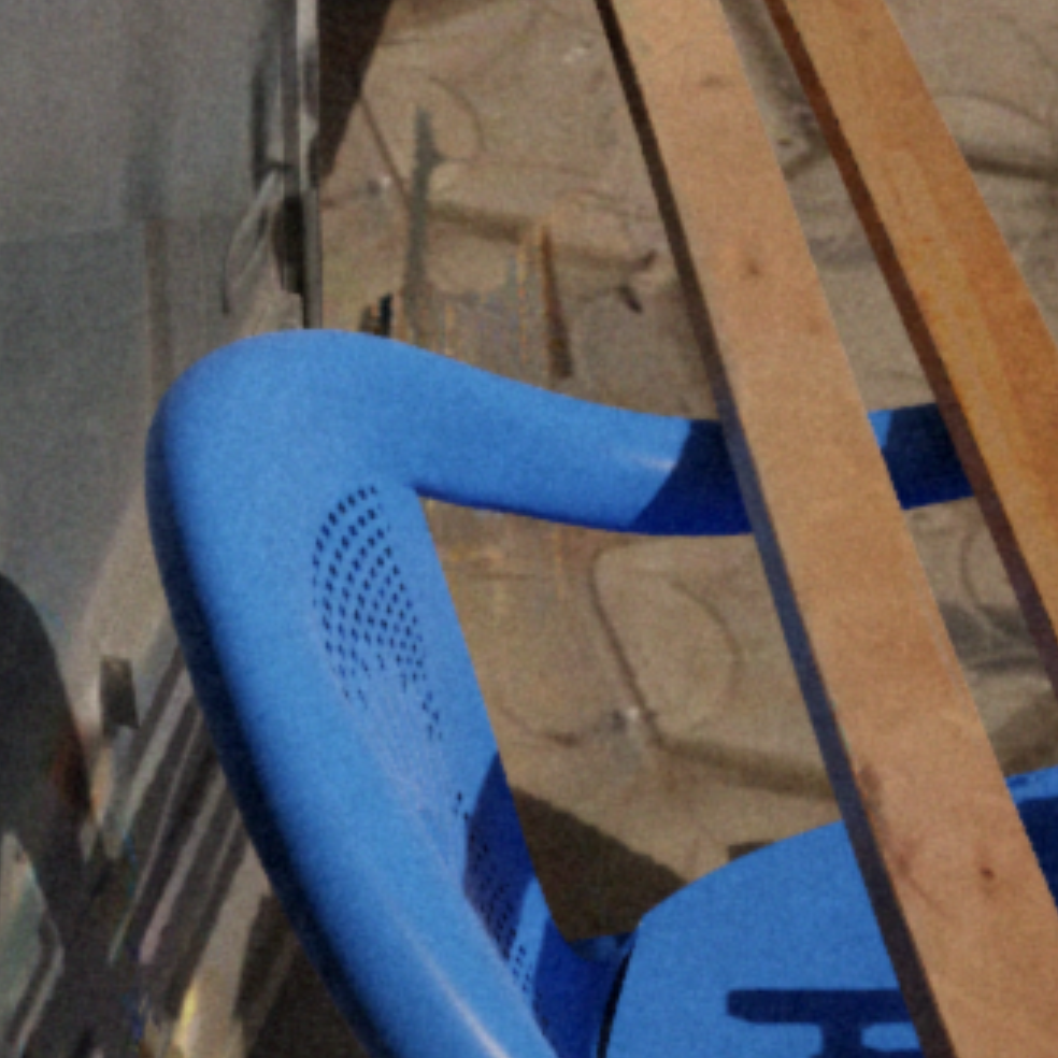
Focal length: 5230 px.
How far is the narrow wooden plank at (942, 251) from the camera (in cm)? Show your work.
Actual size ≈ 5.2 cm
Edge pixels: (883, 276), (996, 229)
Size in the image = √((996 − 883)² + (276 − 229)²) = 122 px
Depth = focal length × actual size / size in the image = 5230 × 5.2 / 122 = 222.9 cm
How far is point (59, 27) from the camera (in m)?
2.090
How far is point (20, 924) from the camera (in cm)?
230.9
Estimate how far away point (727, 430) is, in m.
2.129
